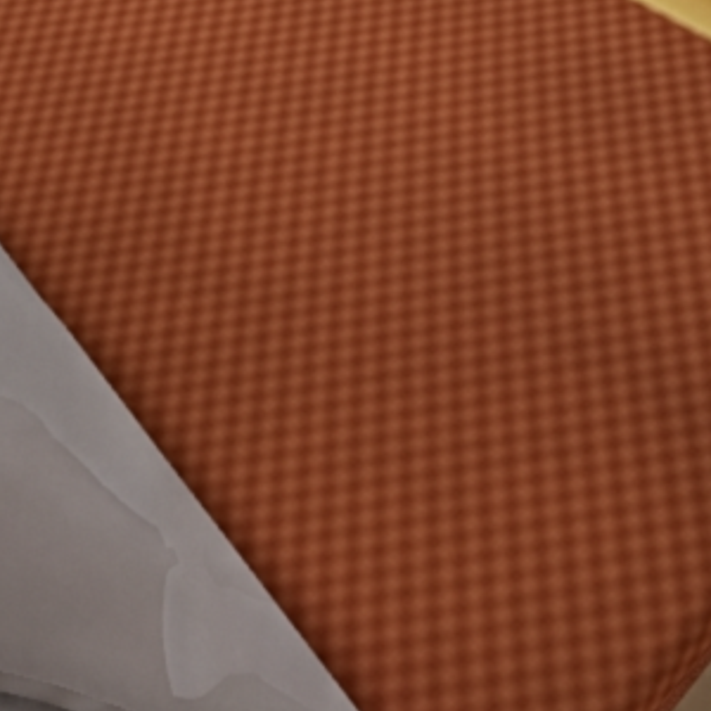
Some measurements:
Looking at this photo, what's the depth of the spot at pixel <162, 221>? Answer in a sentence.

It's 26.9 cm away.

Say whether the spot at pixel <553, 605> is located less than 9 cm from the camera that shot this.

no

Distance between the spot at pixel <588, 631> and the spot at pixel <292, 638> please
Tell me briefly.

5.8 cm

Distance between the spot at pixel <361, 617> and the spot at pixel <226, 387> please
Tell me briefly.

About 6.2 cm, straight-line.

